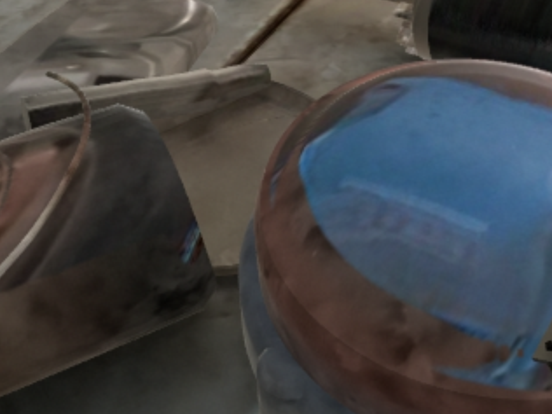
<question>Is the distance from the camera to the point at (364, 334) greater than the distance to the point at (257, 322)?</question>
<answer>no</answer>
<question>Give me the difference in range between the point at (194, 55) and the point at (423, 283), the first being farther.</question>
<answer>approximately 34 cm</answer>
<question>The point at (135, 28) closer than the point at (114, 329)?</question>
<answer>no</answer>
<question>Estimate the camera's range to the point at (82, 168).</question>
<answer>approximately 45 cm</answer>
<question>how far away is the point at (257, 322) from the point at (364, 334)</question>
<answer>approximately 8 cm</answer>
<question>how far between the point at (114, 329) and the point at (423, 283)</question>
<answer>approximately 16 cm</answer>
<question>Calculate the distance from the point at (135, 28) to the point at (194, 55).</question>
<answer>approximately 5 cm</answer>
